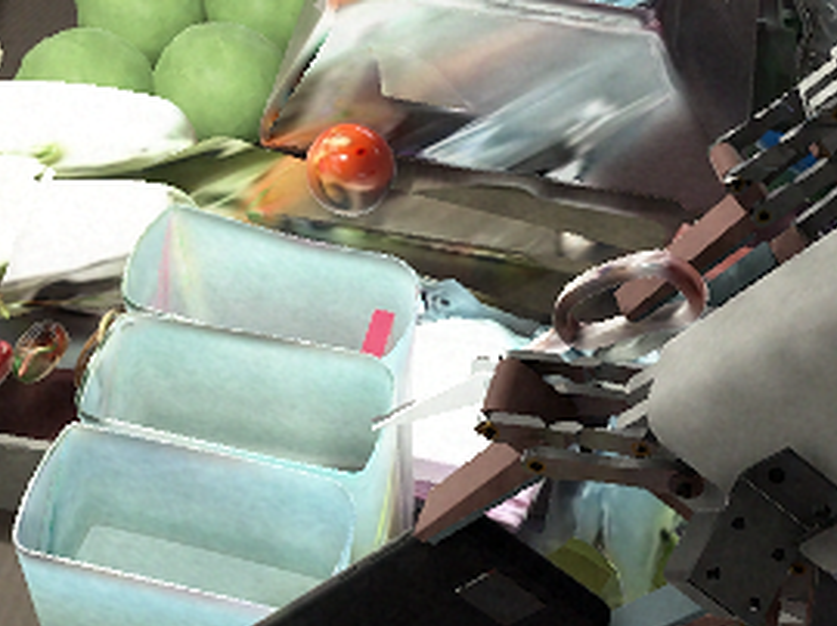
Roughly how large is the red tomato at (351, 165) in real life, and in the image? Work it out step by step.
Actual size ≈ 6.0 cm
Edges: (351, 123), (351, 213)
Size in pixels = 213 - 123 = 90 px
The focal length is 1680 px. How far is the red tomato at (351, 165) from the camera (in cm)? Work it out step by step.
Depth = focal length · actual size / size in pixels = 1680 · 6.0 / 90 = 112.0 cm
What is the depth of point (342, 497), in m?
0.817
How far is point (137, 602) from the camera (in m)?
0.793
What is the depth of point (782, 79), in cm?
128.6
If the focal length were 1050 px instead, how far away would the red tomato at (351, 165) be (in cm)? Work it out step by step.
Depth = focal length · actual size / size in pixels = 1050 · 6.0 / 90 = 70.0 cm
